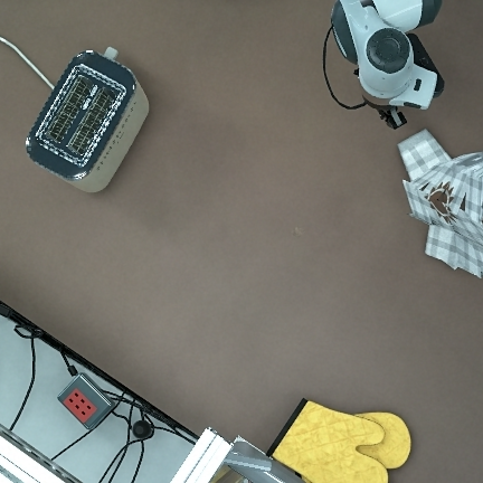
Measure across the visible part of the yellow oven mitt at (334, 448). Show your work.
True size ≈ 20.7 cm
Opposite edges: (280, 431), (384, 465)
Size in pixels = √((384 - 280)² + (465 - 431)²) = 109 px
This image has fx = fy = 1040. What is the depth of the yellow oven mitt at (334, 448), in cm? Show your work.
Depth = focal length · true size / size in pixels = 1040 · 20.7 / 109 = 197.5 cm
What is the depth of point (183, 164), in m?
2.156
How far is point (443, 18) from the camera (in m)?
2.113
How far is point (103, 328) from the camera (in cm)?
213.8
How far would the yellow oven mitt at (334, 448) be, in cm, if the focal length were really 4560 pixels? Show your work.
Depth = focal length · true size / size in pixels = 4560 · 20.7 / 109 = 866.0 cm
